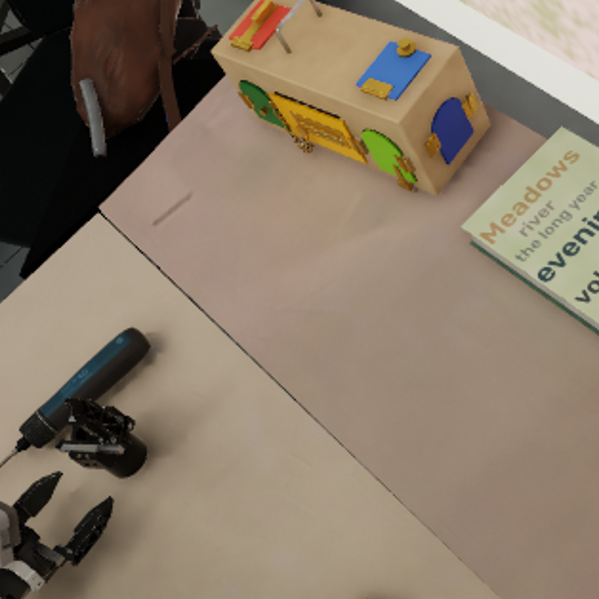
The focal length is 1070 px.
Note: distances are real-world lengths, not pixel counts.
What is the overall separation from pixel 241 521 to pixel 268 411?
0.412 ft

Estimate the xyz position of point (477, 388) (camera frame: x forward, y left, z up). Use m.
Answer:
(1.068, -0.180, -0.090)

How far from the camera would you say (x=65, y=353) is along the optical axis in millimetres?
1338

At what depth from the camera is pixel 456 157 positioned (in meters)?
1.217

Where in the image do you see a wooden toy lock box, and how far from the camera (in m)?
(418, 100), 1.130 m

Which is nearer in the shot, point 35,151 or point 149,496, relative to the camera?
point 149,496

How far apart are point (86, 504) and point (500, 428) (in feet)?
1.550

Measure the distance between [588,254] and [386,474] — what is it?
0.300 metres

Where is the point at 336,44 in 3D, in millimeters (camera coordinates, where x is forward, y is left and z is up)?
(1224, -43, 288)

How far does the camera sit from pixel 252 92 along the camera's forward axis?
132.0 centimetres

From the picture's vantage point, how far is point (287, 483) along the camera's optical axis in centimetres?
110.7

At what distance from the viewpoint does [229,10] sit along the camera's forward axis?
9.542ft

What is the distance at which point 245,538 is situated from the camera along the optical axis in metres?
1.094

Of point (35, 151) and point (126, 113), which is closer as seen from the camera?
point (126, 113)

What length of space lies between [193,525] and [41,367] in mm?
332

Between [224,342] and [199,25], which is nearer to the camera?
[224,342]

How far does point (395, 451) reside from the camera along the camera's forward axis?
42.16 inches

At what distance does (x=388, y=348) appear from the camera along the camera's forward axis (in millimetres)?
1140
